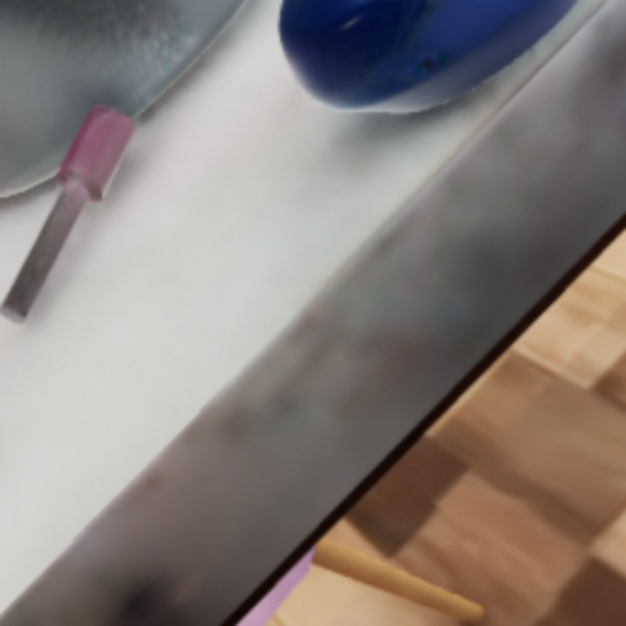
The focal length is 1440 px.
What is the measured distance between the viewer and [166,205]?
168 mm

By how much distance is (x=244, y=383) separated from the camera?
0.431 feet

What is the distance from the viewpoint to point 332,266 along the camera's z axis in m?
0.13

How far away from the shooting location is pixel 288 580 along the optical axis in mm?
680

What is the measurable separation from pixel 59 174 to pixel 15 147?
16mm

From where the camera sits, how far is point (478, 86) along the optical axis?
139 millimetres

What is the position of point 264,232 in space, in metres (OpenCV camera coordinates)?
(-0.005, -0.008, 0.147)

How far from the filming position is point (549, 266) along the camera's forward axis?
14.0cm

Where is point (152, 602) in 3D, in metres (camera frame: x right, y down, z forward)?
(-0.015, 0.027, 0.135)

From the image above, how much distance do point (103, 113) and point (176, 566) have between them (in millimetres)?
69

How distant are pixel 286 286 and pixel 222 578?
0.094ft

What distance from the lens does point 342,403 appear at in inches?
5.35

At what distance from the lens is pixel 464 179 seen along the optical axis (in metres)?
0.13

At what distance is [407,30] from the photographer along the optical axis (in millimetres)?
129

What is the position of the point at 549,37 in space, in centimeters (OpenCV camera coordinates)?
(2.2, -2.5, 13.6)
